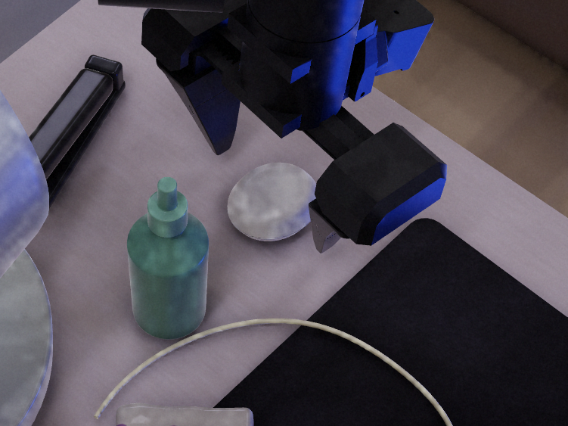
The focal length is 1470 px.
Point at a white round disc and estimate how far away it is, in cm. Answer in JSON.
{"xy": [256, 200], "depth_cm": 84.9}
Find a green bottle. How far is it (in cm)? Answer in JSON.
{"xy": [176, 307], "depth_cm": 80.0}
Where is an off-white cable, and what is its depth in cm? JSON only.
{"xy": [126, 379], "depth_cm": 81.5}
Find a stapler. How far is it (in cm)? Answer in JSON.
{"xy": [51, 140], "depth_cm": 85.9}
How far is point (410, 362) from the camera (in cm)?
81.9
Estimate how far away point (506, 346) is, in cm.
82.2
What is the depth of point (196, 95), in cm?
82.3
